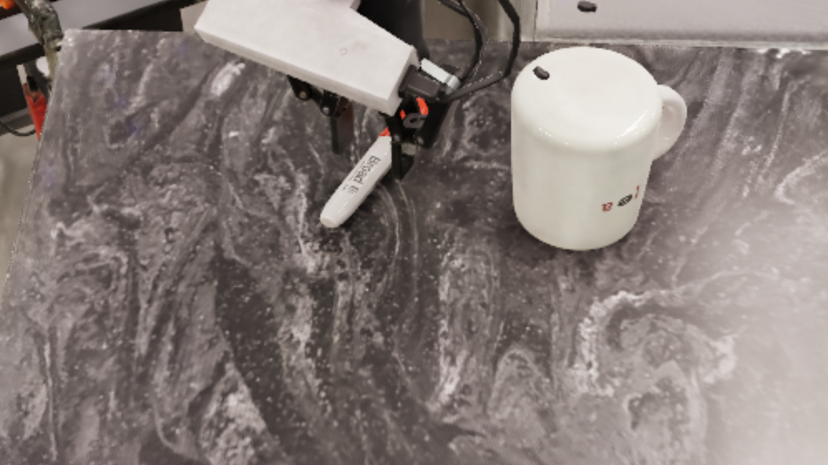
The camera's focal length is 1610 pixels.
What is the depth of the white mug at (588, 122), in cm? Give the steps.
Physical size ≈ 13.5 cm
Endpoints: (532, 235), (623, 56)
Size in the image = √((623 − 532)² + (235 − 56)²) = 201 px
Distance = focal length × physical size ÷ size in the image = 1610 × 13.5 ÷ 201 = 108.1 cm
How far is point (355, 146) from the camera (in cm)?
117.3
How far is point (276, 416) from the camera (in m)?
1.023
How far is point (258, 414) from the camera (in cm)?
102.3
